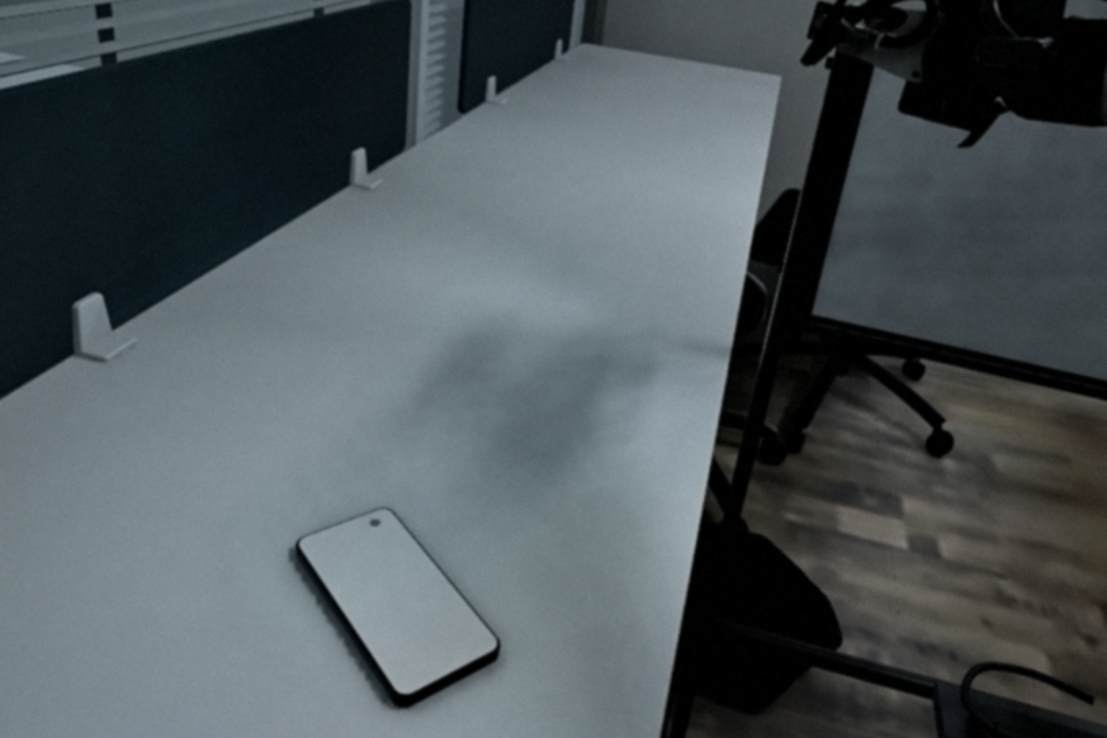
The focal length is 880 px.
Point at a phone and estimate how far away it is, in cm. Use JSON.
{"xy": [423, 645], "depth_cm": 55.6}
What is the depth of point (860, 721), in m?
1.47
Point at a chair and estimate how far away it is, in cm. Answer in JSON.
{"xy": [839, 366], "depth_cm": 229.3}
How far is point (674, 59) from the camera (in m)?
2.58
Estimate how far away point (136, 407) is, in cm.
75.9
